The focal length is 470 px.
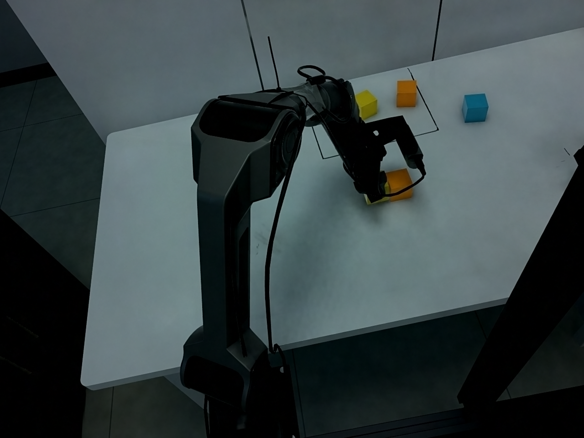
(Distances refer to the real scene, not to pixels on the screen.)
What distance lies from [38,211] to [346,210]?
1.67 meters

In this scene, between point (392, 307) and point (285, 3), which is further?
point (285, 3)

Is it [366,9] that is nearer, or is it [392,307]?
[392,307]

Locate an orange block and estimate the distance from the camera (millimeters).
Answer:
(409, 98), 996 millimeters

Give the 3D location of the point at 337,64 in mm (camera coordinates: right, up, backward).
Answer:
(103, 348, -1056)

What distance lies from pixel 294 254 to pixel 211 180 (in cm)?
42.2

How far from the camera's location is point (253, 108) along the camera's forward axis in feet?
1.51

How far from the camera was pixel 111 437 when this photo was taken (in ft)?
4.72

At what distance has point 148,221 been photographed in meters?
0.94

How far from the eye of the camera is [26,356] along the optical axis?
1.26 metres

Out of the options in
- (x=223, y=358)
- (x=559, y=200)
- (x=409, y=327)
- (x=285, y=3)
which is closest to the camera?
(x=223, y=358)

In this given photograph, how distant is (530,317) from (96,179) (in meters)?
2.04

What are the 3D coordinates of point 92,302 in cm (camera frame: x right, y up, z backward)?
(-36.1, -15.1, -84.6)

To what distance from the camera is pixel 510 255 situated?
2.560 feet

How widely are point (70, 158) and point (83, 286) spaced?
840mm

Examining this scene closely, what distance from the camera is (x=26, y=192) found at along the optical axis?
2117mm

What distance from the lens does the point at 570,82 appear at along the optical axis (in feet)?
3.24

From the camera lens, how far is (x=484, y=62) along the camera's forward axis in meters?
1.06
